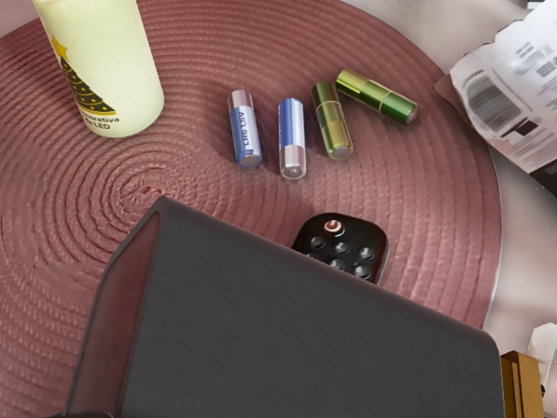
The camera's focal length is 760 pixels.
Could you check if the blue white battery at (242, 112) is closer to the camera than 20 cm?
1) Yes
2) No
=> 2
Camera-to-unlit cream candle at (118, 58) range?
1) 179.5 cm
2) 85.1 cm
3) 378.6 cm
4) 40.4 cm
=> 4
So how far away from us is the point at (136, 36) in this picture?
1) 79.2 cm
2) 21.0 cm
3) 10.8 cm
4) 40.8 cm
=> 4
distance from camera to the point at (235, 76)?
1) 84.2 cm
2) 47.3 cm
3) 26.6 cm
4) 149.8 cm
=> 2
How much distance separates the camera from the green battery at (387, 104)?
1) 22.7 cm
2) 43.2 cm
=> 2
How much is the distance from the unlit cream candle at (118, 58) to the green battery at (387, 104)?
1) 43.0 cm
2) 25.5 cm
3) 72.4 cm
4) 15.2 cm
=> 4
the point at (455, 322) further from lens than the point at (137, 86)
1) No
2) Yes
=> 1
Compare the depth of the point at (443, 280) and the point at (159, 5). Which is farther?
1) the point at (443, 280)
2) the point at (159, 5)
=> 2
